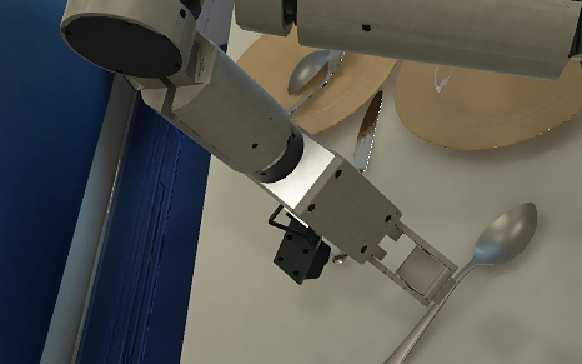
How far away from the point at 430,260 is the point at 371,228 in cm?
5.4

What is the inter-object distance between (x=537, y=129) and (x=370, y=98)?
19.6 centimetres

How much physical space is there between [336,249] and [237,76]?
42.4 cm

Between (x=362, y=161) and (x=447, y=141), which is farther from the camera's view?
(x=362, y=161)

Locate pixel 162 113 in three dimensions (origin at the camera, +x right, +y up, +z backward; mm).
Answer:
(-60, 32, -421)

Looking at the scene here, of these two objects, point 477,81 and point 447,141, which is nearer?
point 447,141

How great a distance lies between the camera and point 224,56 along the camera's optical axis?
1.399 ft

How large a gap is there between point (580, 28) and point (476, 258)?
0.390 m

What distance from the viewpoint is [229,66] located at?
1.401 feet

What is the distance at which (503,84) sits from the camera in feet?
2.897

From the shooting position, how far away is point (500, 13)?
36.3 centimetres

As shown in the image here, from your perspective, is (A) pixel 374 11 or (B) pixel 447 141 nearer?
(A) pixel 374 11

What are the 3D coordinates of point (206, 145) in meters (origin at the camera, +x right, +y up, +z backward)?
(-0.042, 0.018, -0.449)

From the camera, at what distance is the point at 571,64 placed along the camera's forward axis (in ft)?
2.808

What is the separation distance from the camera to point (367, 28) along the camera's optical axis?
37.8 centimetres

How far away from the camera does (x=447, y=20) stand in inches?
14.50

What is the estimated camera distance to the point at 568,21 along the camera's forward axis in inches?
14.15
